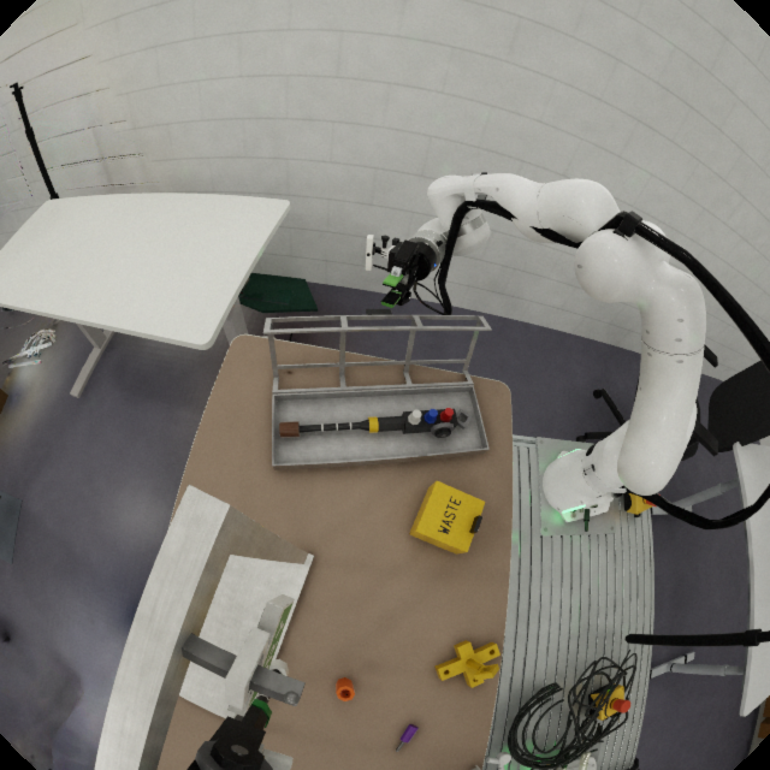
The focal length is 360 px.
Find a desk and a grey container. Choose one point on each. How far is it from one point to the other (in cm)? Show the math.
Desk: pixel (102, 267), depth ≈ 82.8 cm
Grey container: pixel (396, 403), depth ≈ 68.3 cm
Gap across the image ≈ 98.3 cm
Depth gap = 82.8 - 68.3 = 14.5 cm
Total distance = sqrt(gap across the image^2 + depth gap^2) = sqrt(98.3^2 + 14.5^2) = 99.4 cm
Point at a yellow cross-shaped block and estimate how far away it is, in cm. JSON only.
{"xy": [490, 651], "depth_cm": 47.5}
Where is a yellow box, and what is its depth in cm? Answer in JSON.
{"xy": [448, 510], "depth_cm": 54.6}
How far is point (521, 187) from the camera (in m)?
0.526
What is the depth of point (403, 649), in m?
0.471
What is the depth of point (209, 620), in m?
0.439
